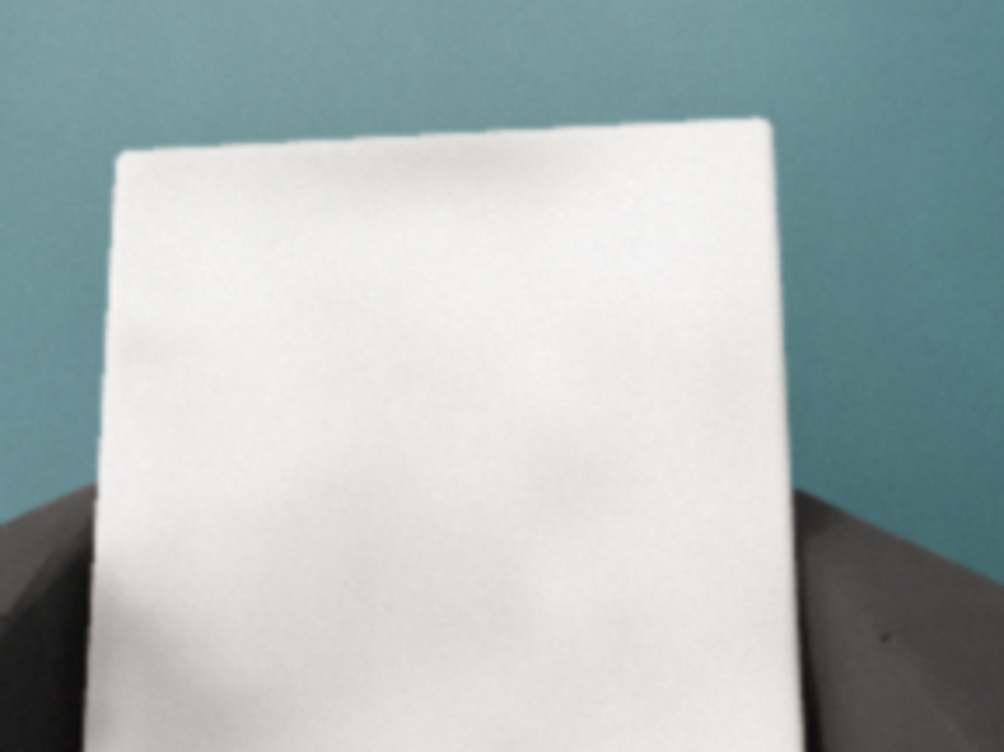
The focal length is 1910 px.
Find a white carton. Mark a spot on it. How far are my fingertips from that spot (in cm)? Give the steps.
Where the fingertips would meet: at (444, 527), depth ≈ 13.0 cm
White carton: at (334, 396), depth ≈ 12.4 cm
Forward = object depth - fingertip depth = 12.4 - 13.0 = -0.6 cm
Right of the fingertips ≈ -0.7 cm
Down from the fingertips ≈ -0.9 cm
Straight-line distance = sqrt(forward^2 + right^2 + down^2) = sqrt((-0.6)^2 + (-0.7)^2 + (-0.9)^2) = 1.3 cm
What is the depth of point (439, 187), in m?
0.13
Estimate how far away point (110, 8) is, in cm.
24.1
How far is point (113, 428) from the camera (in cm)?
12.3
